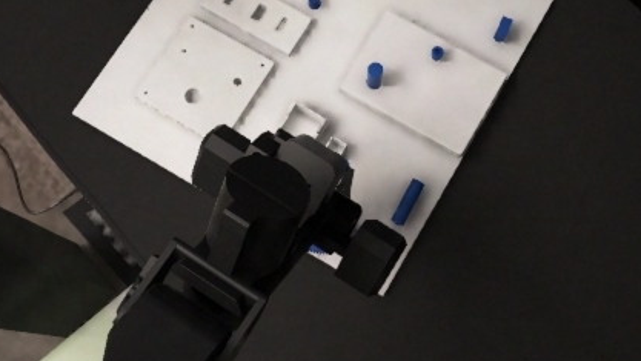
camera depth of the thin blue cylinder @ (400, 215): 79.6 centimeters.
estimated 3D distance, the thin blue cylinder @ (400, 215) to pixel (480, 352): 15.9 centimeters.
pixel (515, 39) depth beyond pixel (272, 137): 26.3 centimeters.
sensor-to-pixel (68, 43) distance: 87.8 centimeters.
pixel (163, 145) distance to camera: 83.9 centimeters.
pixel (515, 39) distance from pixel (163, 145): 40.0 centimeters.
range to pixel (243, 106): 83.8 centimeters.
